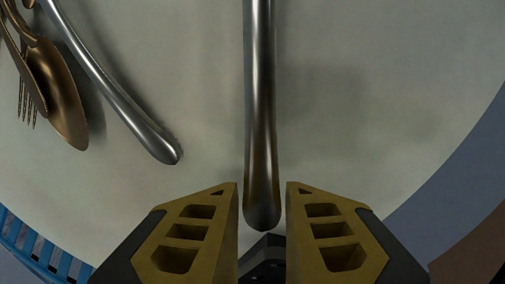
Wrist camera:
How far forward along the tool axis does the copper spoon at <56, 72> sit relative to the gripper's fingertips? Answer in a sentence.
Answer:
The axial distance from the jaws to the copper spoon at <56, 72> is 1.0 inches.
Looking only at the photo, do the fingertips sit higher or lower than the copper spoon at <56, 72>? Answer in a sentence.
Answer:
In the photo, the fingertips appear lower than the copper spoon at <56, 72>.
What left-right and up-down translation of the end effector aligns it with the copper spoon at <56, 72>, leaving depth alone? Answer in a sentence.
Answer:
To point right at the copper spoon at <56, 72>, I need to shift 4.7 inches left and 2.0 inches up.
